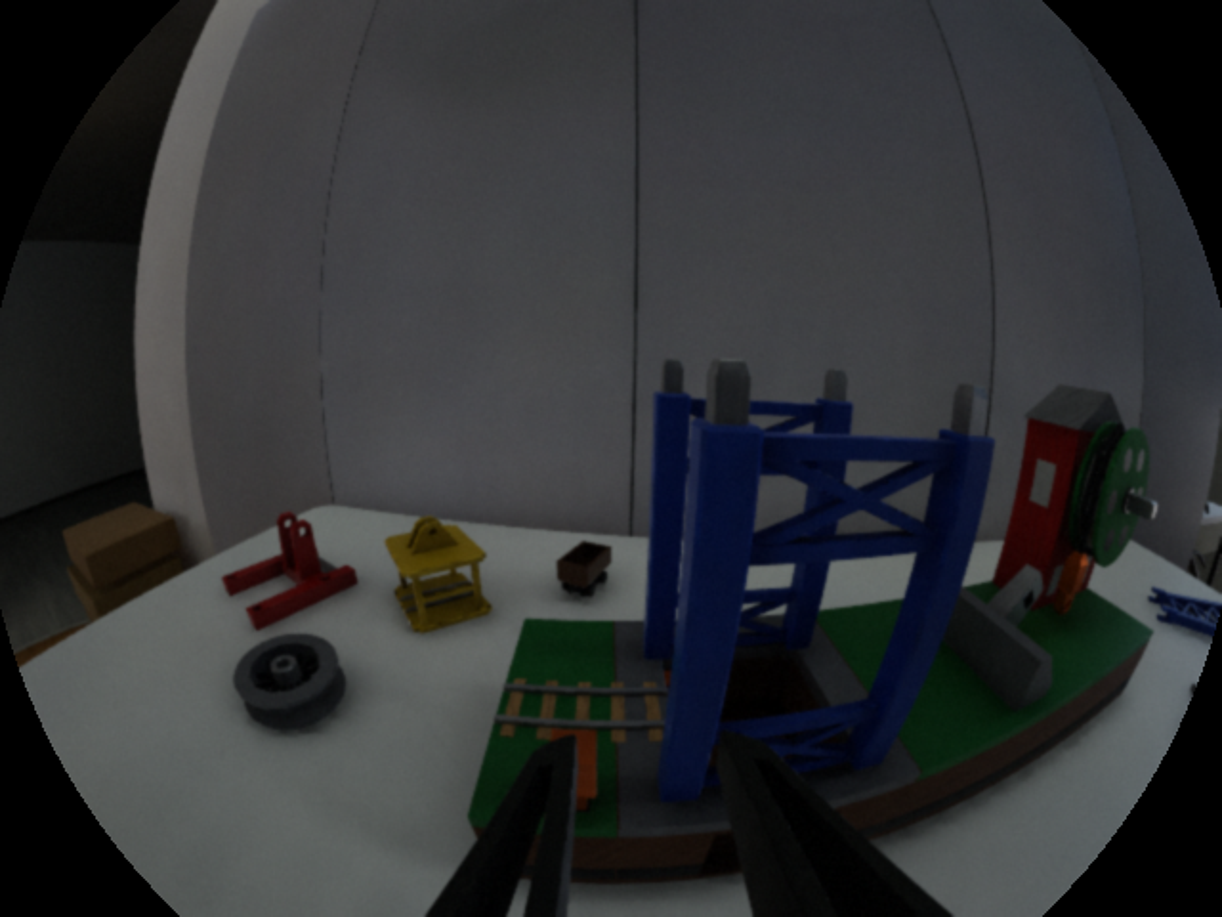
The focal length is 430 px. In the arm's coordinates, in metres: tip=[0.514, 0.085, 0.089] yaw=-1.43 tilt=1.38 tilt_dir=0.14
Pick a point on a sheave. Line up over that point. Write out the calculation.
Sheave: pixel (293, 703)
Where the gripper would land: (628, 913)
Error right in the image ≈ -0.165 m
Error up in the image ≈ 0.065 m
Image right, in the arm's axes = (cos(yaw), sin(yaw)) = (cos(-1.43), sin(-1.43)) = (0.140, -0.990)
Image up, in the arm's axes = (-sin(yaw), cos(yaw)) = (0.990, 0.140)
Move = error right × image right + error up × image up = -0.165 × (0.140, -0.990) + 0.065 × (0.990, 0.140) = (0.041, 0.172) m
Target = tip + move = (0.514, 0.085) + (0.041, 0.172) = (0.555, 0.257) m
Distance to move = √(0.041² + 0.172²) = 0.177 m
Lined up before moving (within 0.02 m)? 0.177 ≥ 0.02, so no
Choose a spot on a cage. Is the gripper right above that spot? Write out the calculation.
Cage: pixel (451, 600)
Where the gripper would land: (628, 913)
Error right in the image ≈ -0.124 m
Error up in the image ≈ 0.207 m
Image right, in the arm's axes = (cos(yaw), sin(yaw)) = (cos(-1.43), sin(-1.43)) = (0.140, -0.990)
Image up, in the arm's axes = (-sin(yaw), cos(yaw)) = (0.990, 0.140)
Move = error right × image right + error up × image up = -0.124 × (0.140, -0.990) + 0.207 × (0.990, 0.140) = (0.188, 0.152) m
Target = tip + move = (0.514, 0.085) + (0.188, 0.152) = (0.702, 0.237) m
Distance to move = √(0.188² + 0.152²) = 0.242 m
Lined up (within 0.02 m)? 0.242 ≥ 0.02, so no
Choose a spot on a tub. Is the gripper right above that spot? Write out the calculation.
Tub: pixel (583, 554)
Where the gripper would land: (628, 913)
Error right in the image ≈ -0.030 m
Error up in the image ≈ 0.267 m
Image right, in the arm's axes = (cos(yaw), sin(yaw)) = (cos(-1.43), sin(-1.43)) = (0.140, -0.990)
Image up, in the arm's axes = (-sin(yaw), cos(yaw)) = (0.990, 0.140)
Move = error right × image right + error up × image up = -0.030 × (0.140, -0.990) + 0.267 × (0.990, 0.140) = (0.260, 0.067) m
Target = tip + move = (0.514, 0.085) + (0.260, 0.067) = (0.774, 0.152) m
Distance to move = √(0.260² + 0.067²) = 0.268 m
Lined up (within 0.02 m)? 0.268 ≥ 0.02, so no
